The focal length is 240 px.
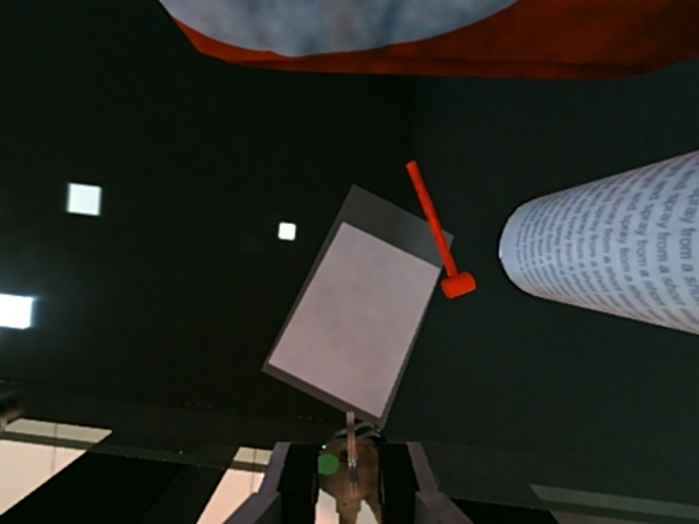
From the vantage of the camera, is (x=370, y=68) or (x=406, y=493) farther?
(x=370, y=68)

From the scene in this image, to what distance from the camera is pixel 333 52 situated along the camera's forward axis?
103 mm

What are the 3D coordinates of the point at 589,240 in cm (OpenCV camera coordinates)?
(7.3, -0.6, 7.3)

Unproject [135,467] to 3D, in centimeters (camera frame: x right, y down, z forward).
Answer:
(-28.3, 27.2, 31.4)

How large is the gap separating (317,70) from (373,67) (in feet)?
0.089

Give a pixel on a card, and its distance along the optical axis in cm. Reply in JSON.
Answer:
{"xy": [374, 258], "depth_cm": 11.6}

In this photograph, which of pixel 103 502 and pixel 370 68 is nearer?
pixel 370 68

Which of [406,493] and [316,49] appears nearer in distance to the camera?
[406,493]

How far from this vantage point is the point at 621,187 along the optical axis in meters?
0.069

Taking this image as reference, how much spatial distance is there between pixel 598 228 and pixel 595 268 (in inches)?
0.47

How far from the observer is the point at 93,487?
28.3 centimetres

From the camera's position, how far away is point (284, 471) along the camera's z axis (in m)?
0.069

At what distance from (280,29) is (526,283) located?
0.147 m

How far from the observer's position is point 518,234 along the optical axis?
104 millimetres

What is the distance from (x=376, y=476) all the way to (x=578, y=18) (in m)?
0.171

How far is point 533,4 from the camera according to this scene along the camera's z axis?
0.077m

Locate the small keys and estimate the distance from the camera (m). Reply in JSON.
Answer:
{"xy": [359, 441], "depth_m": 0.076}

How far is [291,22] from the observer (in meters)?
0.090

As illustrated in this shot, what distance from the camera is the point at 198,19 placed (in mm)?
93
